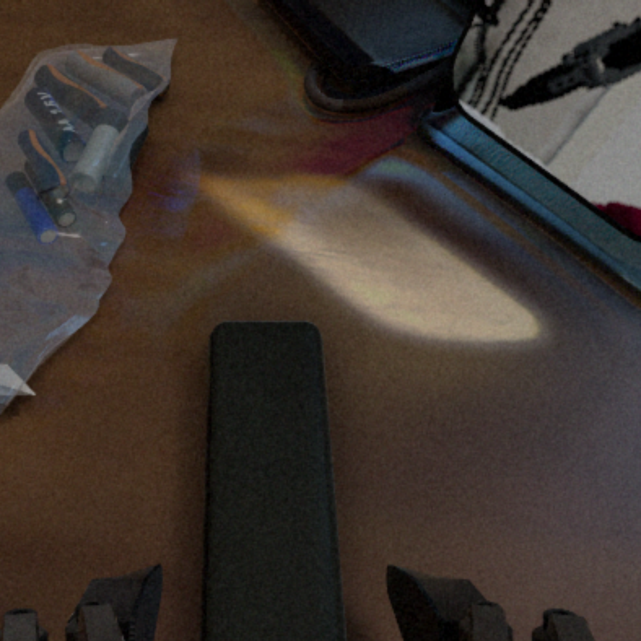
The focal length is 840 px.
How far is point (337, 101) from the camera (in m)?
0.436
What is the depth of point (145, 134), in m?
0.418
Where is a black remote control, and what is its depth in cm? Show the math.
Location: (283, 399)
Endpoints: (203, 485), (334, 485)
Apparent span = 334 - 203 = 131 px
Actual span: about 4.5 cm
Distance from the camera = focal length * actual span / apparent span = 840 * 4.5 / 131 = 28.9 cm
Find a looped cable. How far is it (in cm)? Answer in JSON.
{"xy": [313, 95], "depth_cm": 44.1}
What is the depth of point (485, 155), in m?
0.402
